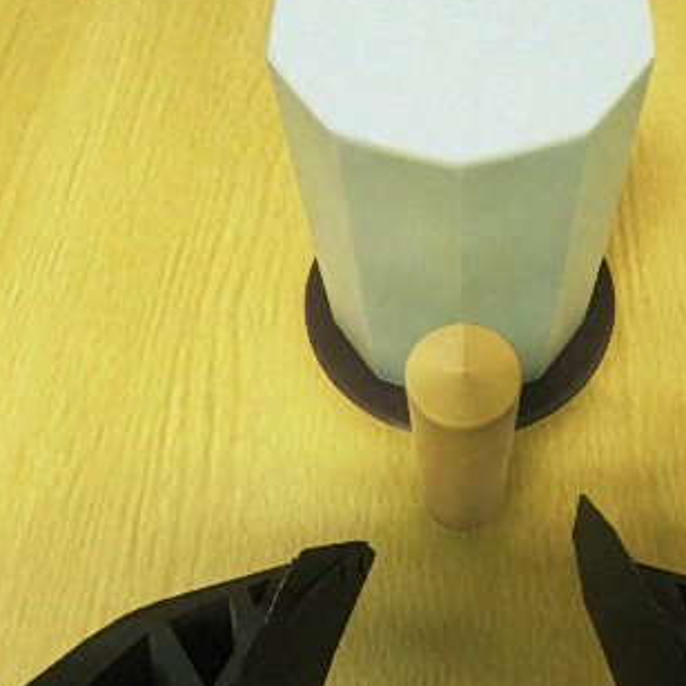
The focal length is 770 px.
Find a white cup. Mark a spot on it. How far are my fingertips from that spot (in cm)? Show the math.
Where the fingertips would meet: at (467, 539), depth ~ 12.6 cm
White cup: at (426, 81), depth ~ 14.9 cm
Ahead = object depth - fingertip depth = 14.9 - 12.6 = 2.3 cm
Right of the fingertips ~ -0.7 cm
Down from the fingertips ~ -8.4 cm
Straight-line distance = sqrt(ahead**2 + right**2 + down**2) = sqrt(2.3**2 + (-0.7)**2 + (-8.4)**2) = 8.7 cm
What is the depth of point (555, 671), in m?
0.201
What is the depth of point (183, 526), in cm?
22.0
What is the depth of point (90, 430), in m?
0.234
